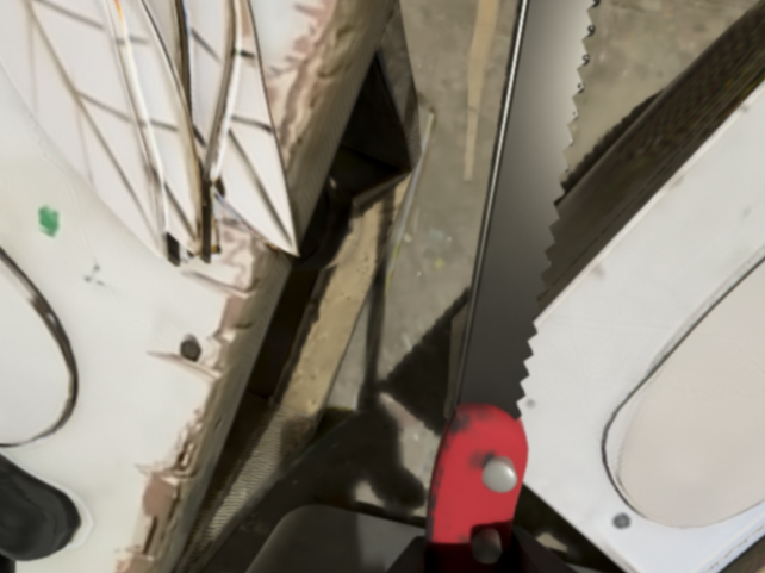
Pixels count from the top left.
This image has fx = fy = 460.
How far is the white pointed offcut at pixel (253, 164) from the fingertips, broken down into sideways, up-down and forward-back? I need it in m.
The move is 0.074 metres left, 0.104 metres up and 0.069 metres forward.
